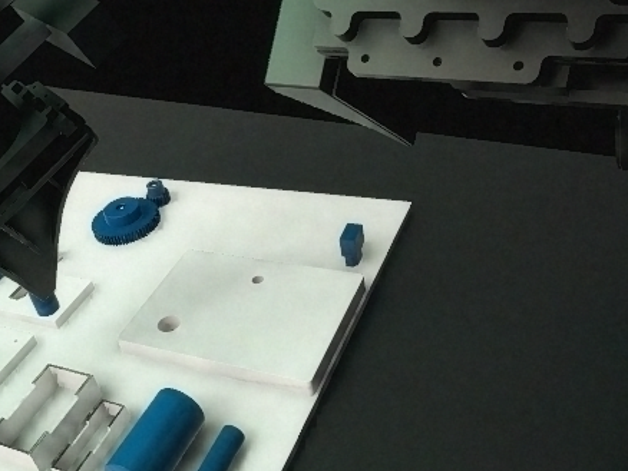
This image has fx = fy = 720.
In camera coordinates, pixel [612, 69] has a depth of 17.8 cm.
The image puts the large blue cylinder located at [146, 470] at a depth of 39.0 cm.
From the viewpoint, the large blue gear located at [141, 214] is farther than pixel [248, 340] by approximately 15.2 cm.
The scene depth at pixel [182, 332] is 49.7 cm.
In this image, the depth of pixel [116, 40] is roughly 38.6 cm.
The image puts pixel [197, 434] at a depth of 44.1 cm.
The scene depth at pixel [380, 59] is 19.4 cm.
In camera coordinates, pixel [471, 384] has a depth of 45.5 cm.
